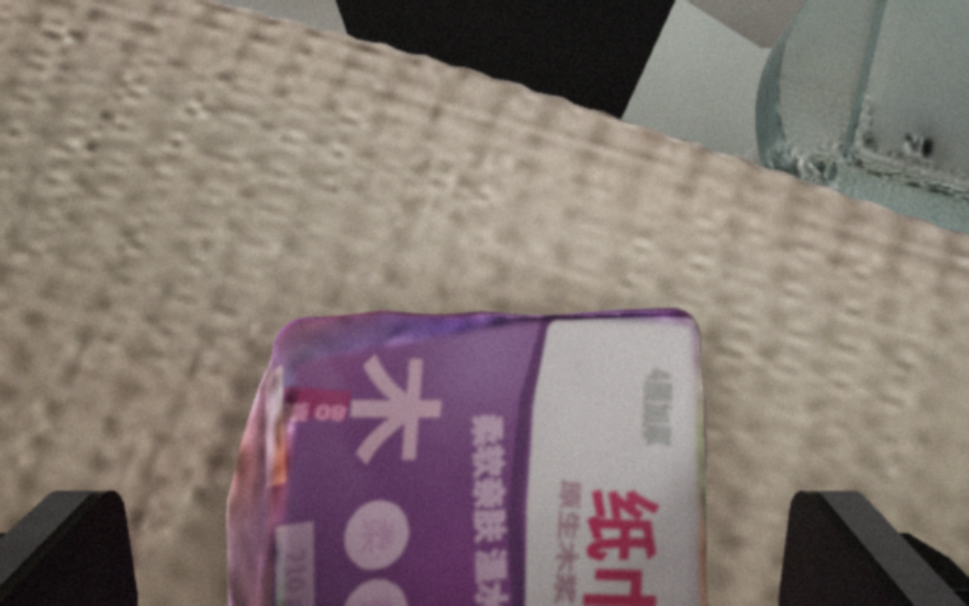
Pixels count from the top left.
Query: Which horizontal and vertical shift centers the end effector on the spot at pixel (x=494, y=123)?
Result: Right 0.6 cm, up 5.1 cm
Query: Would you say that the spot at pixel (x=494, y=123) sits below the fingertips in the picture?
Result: No
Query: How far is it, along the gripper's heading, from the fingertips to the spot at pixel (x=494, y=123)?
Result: 8.0 cm
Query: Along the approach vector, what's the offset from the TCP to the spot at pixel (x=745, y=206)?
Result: 7.2 cm
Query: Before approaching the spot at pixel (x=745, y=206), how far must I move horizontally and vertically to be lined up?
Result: Right 6.1 cm, up 3.4 cm
